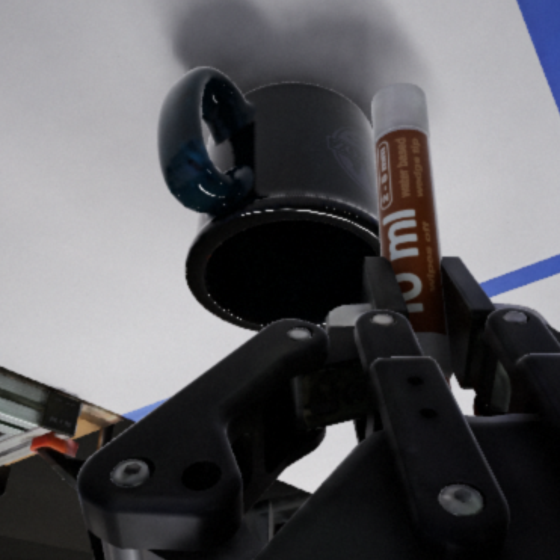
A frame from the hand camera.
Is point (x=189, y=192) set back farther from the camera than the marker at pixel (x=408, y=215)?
yes

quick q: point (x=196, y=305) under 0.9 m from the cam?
yes

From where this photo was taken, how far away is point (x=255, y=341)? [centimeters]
From the viewpoint of this photo, point (x=255, y=341) is 11.8 cm away.

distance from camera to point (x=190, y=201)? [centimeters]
The z-distance from the camera to point (x=190, y=201) is 25.7 cm.

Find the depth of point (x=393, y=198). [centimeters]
Point (x=393, y=198) has a depth from the camera of 16.8 cm.

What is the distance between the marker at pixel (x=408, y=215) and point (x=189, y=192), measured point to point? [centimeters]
The marker at pixel (x=408, y=215) and point (x=189, y=192) are 11.8 cm apart.

